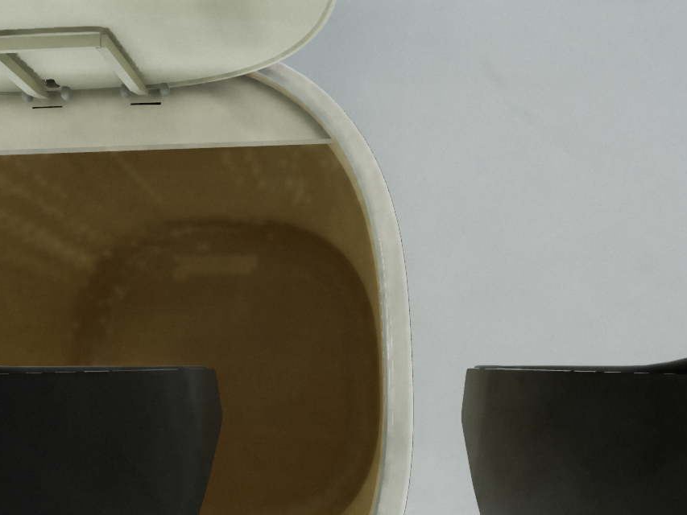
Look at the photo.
range to point x=433, y=311 (cm) ... 26.8
point x=588, y=228 depth estimate (cm) ... 27.1
camera range gap point x=198, y=329 over point x=237, y=14 (cm) ... 15.2
spatial distance point x=433, y=311 to point x=349, y=170 (cm) ... 13.5
